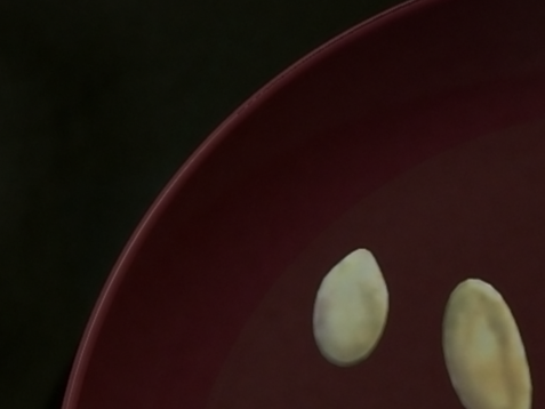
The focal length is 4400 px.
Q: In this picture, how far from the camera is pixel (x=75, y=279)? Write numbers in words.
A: six hundred eighty-six millimetres
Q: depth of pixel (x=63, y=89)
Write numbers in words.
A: six hundred ninety-eight millimetres
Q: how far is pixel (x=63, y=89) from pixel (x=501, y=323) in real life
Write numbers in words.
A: eighty millimetres
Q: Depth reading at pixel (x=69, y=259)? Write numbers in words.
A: six hundred eighty-seven millimetres
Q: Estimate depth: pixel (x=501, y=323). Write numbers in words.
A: six hundred seventy-seven millimetres
